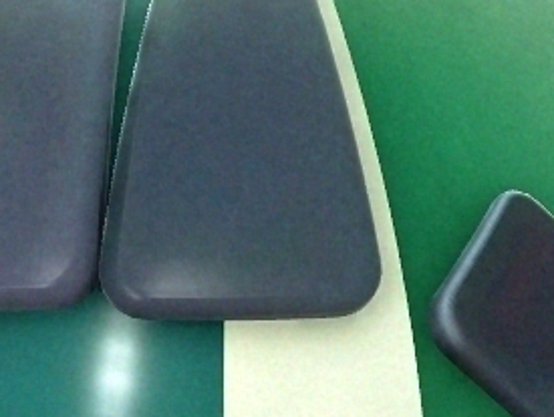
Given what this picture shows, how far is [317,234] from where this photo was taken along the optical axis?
8.1cm

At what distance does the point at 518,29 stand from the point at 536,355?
15.6 centimetres

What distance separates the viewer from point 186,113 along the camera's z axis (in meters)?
0.094

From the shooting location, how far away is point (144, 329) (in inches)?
2.96

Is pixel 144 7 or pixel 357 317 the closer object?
pixel 357 317

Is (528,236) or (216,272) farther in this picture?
(528,236)

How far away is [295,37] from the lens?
0.113 meters

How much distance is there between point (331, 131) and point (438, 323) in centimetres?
4.7

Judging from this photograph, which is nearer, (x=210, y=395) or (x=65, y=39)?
(x=210, y=395)

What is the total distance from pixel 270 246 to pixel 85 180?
40 mm

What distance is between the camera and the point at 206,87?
99mm

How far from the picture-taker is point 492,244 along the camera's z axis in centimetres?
9.4

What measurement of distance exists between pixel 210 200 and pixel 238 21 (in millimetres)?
60

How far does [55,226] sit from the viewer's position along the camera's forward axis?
0.247ft

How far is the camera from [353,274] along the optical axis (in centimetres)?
7.8

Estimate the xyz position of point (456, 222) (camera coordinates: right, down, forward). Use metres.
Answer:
(0.045, 0.004, 0.103)

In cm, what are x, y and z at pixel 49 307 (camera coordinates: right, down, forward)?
(-4.2, 1.9, 7.1)
